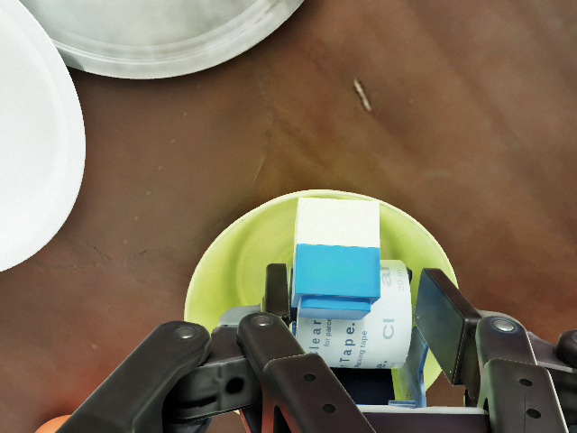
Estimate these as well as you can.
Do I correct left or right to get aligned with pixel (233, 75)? left
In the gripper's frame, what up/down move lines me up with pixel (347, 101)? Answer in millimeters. 57 mm up
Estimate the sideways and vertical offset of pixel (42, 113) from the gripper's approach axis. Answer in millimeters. 133 mm to the left; 52 mm up
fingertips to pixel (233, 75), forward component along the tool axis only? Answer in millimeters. 81 mm
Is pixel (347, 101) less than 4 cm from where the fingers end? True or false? false
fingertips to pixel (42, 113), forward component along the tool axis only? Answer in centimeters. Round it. 8 cm
